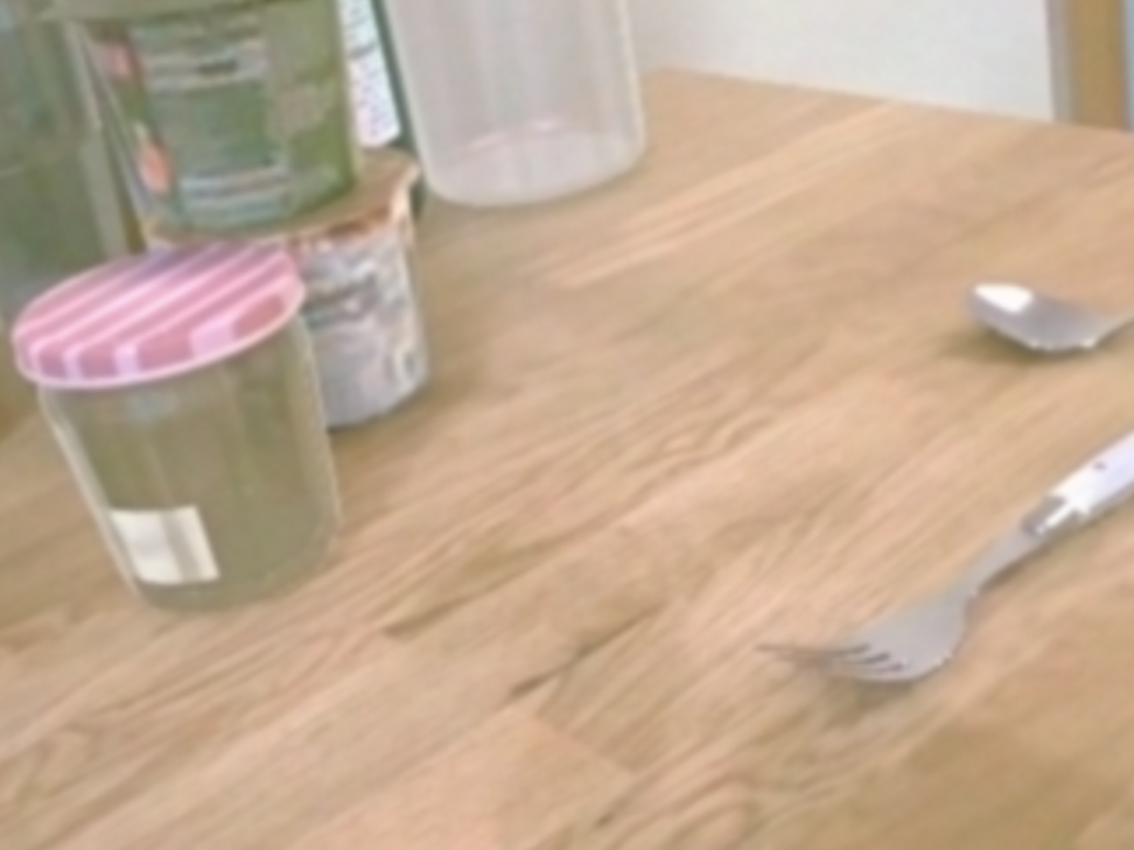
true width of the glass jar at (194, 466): 3in
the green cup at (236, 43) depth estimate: 22in
